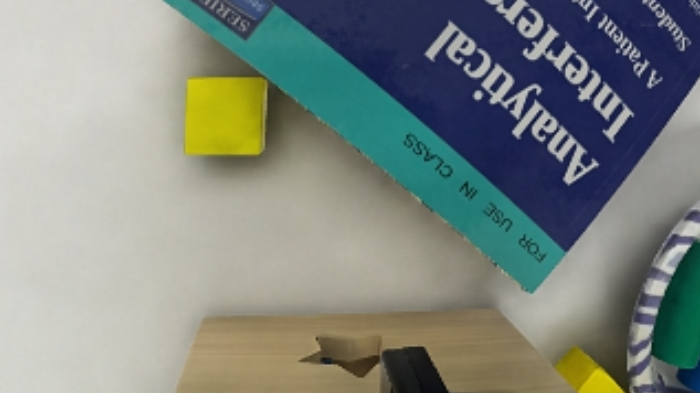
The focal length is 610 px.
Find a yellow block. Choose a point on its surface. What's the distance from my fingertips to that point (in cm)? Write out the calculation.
Where the fingertips would meet: at (400, 377), depth ≈ 16.8 cm
Yellow block: at (232, 120), depth ≈ 22.5 cm
Ahead = object depth − fingertip depth = 22.5 − 16.8 = 5.7 cm
Right of the fingertips ≈ -5.4 cm
Down from the fingertips ≈ -8.5 cm
Distance = √(ahead² + right² + down²) = √(5.7² + (-5.4)² + (-8.5)²) = 11.6 cm
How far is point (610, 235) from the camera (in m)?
0.273
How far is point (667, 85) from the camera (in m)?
0.213
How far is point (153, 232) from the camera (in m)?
0.264
